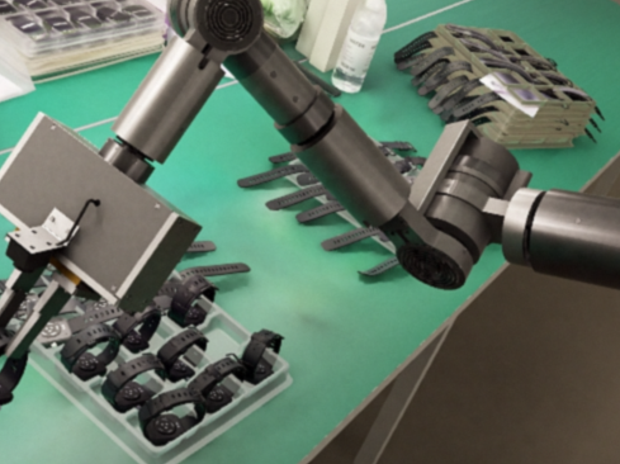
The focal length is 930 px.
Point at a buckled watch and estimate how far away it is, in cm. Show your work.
Position in the image: (157, 432)
Endpoints: (142, 432), (201, 393)
Size in the image = sqrt((201 - 142)**2 + (432 - 393)**2) = 71 px
Real size ~ 7.2 cm
Depth = focal length * real size / size in the image = 930 * 7.2 / 71 = 94.3 cm
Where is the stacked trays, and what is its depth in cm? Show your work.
Position in the image: (474, 79)
Endpoints: (403, 46), (596, 125)
Size in the image = sqrt((596 - 403)**2 + (125 - 46)**2) = 209 px
Real size ~ 43.9 cm
Depth = focal length * real size / size in the image = 930 * 43.9 / 209 = 195.3 cm
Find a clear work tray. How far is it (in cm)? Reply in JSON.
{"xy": [240, 407], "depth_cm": 104.5}
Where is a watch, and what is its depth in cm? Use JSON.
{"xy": [274, 204], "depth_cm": 139.4}
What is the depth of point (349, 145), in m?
0.802
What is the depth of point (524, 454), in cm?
230.5
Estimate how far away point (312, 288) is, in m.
1.276
